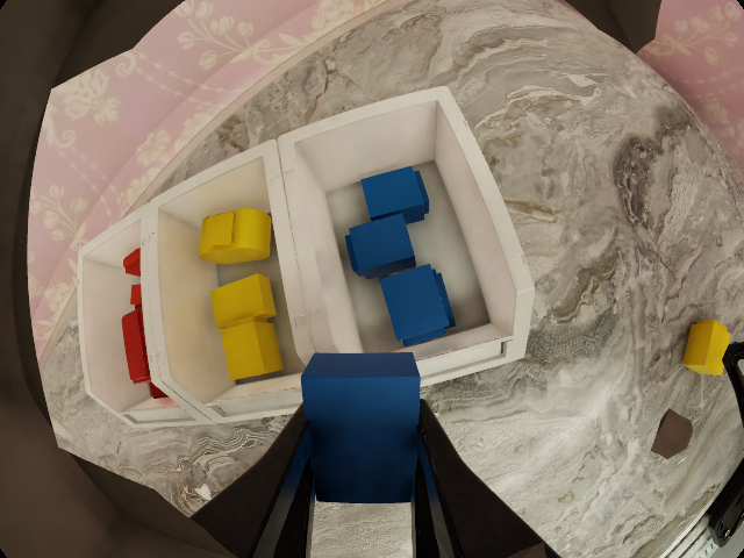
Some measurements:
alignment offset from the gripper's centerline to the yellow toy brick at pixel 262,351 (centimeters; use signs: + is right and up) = (-8, -6)
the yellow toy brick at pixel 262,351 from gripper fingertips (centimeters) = 14
